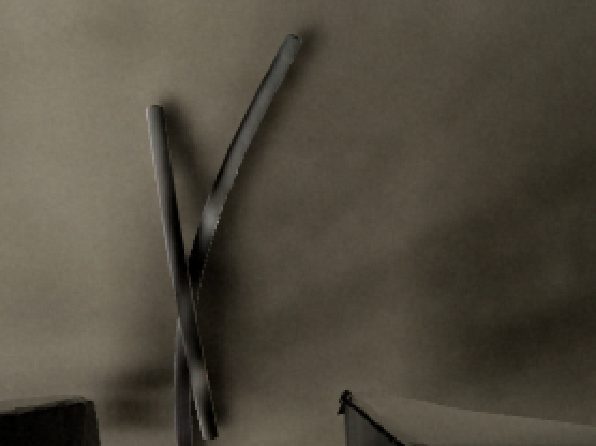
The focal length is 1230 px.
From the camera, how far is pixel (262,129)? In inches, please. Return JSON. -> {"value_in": 5.7}
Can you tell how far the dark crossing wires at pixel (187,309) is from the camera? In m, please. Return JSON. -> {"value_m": 0.146}
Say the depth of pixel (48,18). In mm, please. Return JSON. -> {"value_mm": 142}
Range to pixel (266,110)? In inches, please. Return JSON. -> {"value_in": 5.7}
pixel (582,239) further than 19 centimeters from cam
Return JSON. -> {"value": false}
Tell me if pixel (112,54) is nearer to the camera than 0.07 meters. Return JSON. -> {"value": false}
